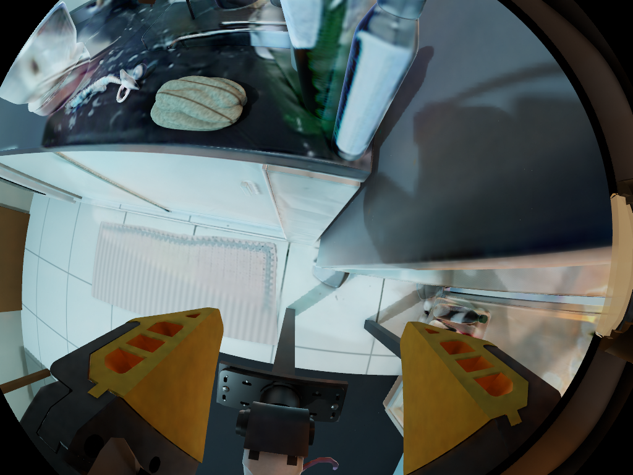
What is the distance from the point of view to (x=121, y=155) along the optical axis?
0.35 m

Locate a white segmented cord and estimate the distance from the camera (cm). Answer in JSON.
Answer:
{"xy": [80, 98], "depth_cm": 22.5}

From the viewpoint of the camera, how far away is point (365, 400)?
3.414 ft

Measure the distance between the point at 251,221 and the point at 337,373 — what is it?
82.2 centimetres

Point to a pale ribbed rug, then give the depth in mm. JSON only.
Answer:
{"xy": [118, 280], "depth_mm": 996}

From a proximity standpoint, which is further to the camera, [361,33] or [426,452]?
[361,33]

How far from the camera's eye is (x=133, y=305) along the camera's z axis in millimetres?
990

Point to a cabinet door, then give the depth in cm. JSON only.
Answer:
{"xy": [99, 189], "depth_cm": 67.4}

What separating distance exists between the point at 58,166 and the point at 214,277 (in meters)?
0.82

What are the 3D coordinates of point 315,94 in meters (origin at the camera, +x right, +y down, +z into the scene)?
(-0.001, -0.138, 0.204)

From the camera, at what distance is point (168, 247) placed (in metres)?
1.05

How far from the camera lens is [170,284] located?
1.03 m

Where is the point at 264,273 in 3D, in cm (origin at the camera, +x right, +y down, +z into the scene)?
(-23.6, 16.3, 107.9)

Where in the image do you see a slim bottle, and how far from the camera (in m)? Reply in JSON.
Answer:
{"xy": [390, 36], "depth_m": 0.090}

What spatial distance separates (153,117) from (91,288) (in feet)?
4.67

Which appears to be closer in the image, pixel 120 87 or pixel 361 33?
pixel 361 33

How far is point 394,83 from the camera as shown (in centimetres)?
12.5

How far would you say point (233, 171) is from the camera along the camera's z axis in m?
0.40

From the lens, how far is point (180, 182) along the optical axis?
0.51 meters

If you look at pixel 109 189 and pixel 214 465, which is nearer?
pixel 109 189

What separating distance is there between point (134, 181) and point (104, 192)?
0.39 m
